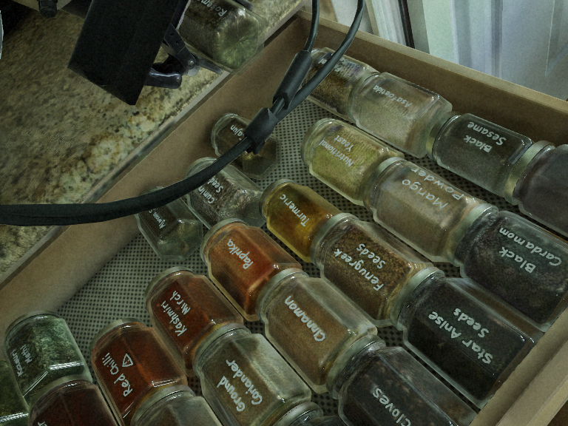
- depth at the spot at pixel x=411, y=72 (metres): 0.50
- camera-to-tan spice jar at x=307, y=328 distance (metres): 0.38
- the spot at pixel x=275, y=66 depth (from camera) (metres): 0.62
